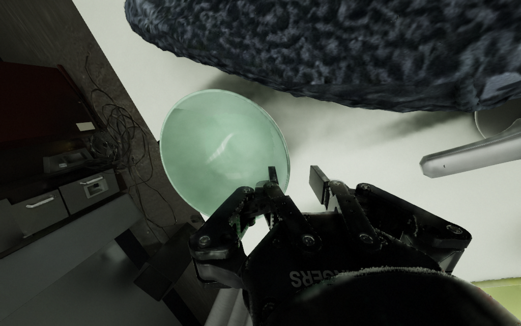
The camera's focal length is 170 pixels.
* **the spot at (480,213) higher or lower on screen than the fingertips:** Lower.
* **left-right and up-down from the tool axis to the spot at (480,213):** Right: 25.3 centimetres; down: 6.4 centimetres.
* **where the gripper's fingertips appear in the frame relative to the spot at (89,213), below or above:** Above.
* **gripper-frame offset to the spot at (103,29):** Left: 27.1 centimetres; up: 17.4 centimetres; forward: 16.5 centimetres.
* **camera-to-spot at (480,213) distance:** 21.4 centimetres.
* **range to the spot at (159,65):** 25.4 centimetres.
